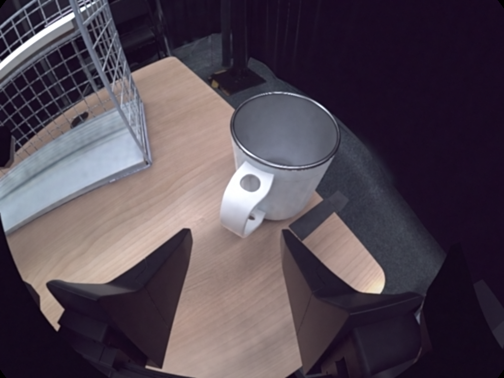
Question: sideways and vertical correction to aim the gripper at the white mug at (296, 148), in inches? A rough figure will do. Format: JSON Use signs: + is left and down.
Answer: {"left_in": -2, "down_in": -1}

Question: The wire rack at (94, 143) closer than 5 inches to the fingertips? Format: JSON
Answer: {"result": false}

Question: gap between jaw tips and the point at (33, 207), in inches? A rough figure will do. Format: JSON
Answer: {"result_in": 13}

